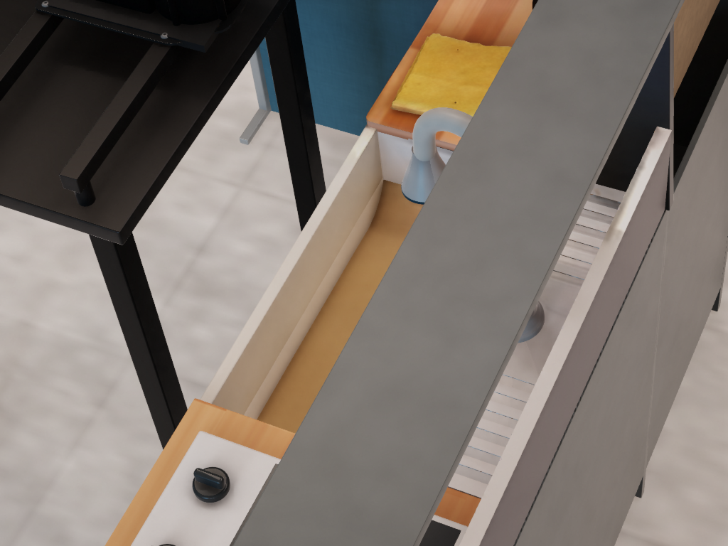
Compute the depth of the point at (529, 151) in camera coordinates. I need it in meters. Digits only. 1.18
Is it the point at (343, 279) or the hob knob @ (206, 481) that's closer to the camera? hob knob @ (206, 481)
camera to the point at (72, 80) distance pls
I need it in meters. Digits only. 1.69
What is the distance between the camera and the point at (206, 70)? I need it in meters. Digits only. 1.69
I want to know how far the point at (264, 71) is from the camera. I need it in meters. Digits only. 2.28
